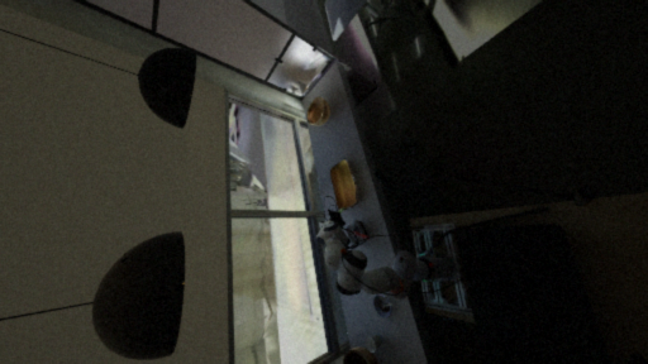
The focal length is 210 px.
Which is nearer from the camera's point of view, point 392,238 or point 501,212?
point 501,212

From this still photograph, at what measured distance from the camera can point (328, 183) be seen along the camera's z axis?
211.4 cm

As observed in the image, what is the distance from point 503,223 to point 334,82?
188.9 centimetres

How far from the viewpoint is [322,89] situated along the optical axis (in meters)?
2.372

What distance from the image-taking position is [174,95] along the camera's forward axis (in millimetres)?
1169

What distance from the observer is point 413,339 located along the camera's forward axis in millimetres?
1335

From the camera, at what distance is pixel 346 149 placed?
6.483 feet

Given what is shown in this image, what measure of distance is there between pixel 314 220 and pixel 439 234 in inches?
45.99

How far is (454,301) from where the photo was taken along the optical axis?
4.115 ft

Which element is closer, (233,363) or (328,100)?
(233,363)

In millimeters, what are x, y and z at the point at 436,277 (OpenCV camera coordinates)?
(659, 562, 1218)

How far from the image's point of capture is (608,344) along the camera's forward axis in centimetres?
83.6

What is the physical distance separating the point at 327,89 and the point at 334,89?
0.441 ft

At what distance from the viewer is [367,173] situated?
5.751 feet

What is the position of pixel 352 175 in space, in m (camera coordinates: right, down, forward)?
(0.249, -0.061, 1.810)

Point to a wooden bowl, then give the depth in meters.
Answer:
(315, 115), 2.321 meters

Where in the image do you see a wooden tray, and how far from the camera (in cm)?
(348,195), 187.4 cm

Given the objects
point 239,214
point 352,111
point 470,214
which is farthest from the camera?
point 352,111

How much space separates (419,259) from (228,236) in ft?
4.340
